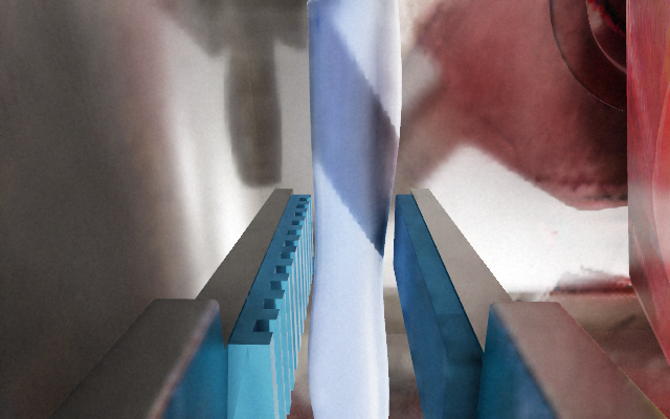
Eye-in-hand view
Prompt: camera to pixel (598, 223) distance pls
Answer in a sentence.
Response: The distance between the lens and pixel (598, 223) is 158 mm.

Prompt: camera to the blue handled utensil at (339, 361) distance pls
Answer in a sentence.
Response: The distance between the lens and the blue handled utensil at (339, 361) is 90 mm.

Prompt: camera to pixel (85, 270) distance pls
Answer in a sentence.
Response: The distance between the lens and pixel (85, 270) is 112 mm.

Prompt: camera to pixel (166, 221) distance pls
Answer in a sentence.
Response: The distance between the lens and pixel (166, 221) is 142 mm.

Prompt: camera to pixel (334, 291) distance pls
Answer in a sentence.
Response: The distance between the lens and pixel (334, 291) is 86 mm.

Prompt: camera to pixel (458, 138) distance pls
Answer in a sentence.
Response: The distance between the lens and pixel (458, 138) is 148 mm.

